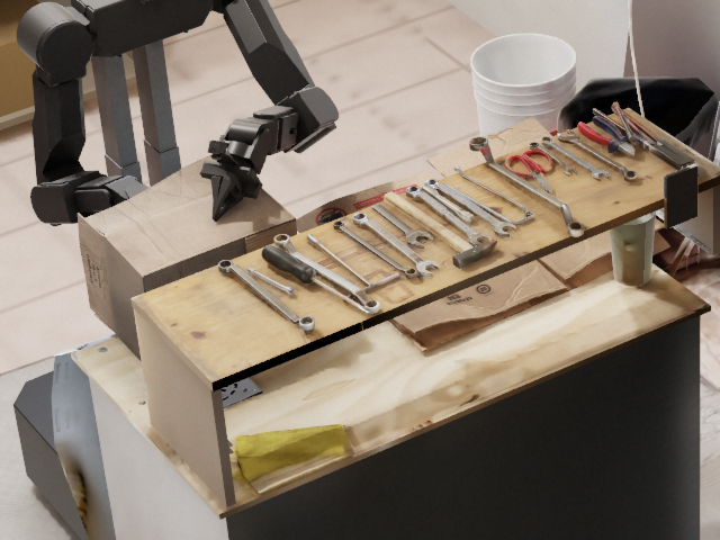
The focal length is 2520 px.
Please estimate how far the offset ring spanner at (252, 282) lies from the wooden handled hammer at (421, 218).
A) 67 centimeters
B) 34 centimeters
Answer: B) 34 centimeters
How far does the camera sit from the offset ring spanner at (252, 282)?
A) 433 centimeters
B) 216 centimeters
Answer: A) 433 centimeters
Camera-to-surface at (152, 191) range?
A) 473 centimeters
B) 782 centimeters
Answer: A) 473 centimeters
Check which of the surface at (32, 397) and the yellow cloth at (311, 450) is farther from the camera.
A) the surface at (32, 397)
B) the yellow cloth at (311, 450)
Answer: A) the surface at (32, 397)
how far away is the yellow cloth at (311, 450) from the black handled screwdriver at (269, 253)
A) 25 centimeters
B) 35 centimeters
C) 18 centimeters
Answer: B) 35 centimeters
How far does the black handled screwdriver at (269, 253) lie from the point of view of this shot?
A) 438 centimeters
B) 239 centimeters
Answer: A) 438 centimeters
